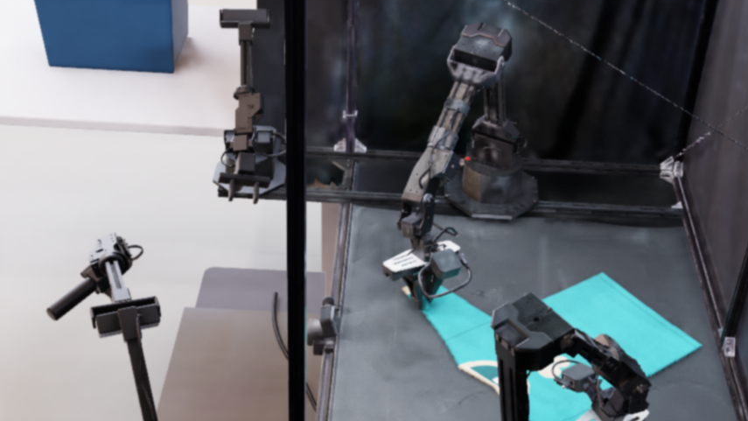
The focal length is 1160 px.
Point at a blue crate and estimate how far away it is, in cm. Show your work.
Location: (101, 8)
Opposite edges: (34, 2), (187, 10)
Size in pixels = sqrt((187 - 34)^2 + (10 - 2)^2) = 153 px
Real size ≈ 38.1 cm
Distance = focal length * real size / size in pixels = 1160 * 38.1 / 153 = 288.9 cm
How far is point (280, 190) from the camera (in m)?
2.494
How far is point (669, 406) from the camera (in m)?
2.079
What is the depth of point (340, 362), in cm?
210.9
